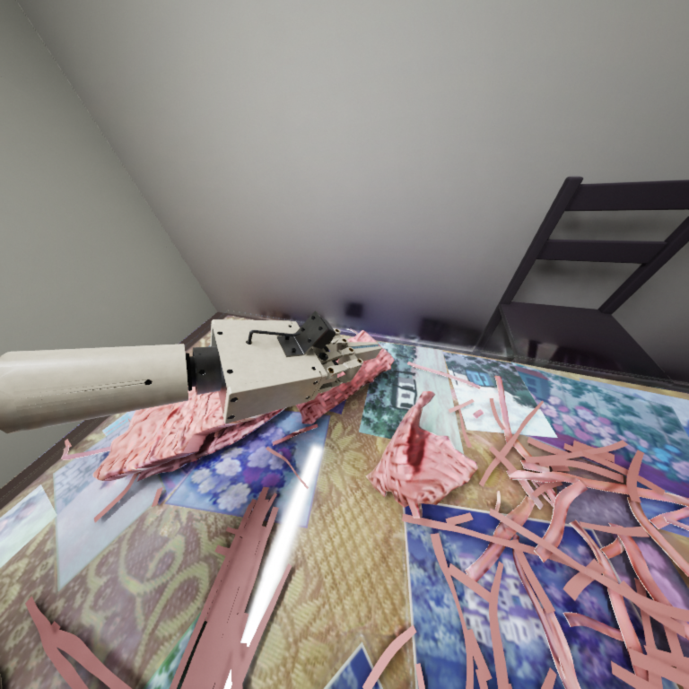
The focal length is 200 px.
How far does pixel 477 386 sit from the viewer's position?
31.1 cm

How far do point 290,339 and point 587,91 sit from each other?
1.107m

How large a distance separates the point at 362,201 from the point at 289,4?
1.854ft

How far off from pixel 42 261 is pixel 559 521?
1.935m

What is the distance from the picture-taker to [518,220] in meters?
0.813

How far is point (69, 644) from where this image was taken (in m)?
0.170

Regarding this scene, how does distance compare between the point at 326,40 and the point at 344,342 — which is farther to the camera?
the point at 326,40

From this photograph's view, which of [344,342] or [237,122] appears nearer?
[344,342]

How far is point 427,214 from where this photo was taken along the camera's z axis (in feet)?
2.935

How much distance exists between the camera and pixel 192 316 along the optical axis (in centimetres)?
171.2

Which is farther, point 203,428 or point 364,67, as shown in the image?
point 364,67

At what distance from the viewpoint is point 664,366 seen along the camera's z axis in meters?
1.024

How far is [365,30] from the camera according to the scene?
2.039 ft

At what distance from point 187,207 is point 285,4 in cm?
101.7

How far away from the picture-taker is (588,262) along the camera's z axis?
83.7 centimetres

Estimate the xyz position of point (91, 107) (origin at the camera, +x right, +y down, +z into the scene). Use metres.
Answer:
(-1.274, -1.197, 1.018)

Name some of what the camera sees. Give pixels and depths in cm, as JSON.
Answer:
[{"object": "pink strip", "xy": [473, 571], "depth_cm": 18.1}, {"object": "dark chair", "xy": [596, 335], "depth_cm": 74.8}]

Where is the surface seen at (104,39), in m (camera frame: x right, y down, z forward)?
(-0.980, -1.248, 0.824)
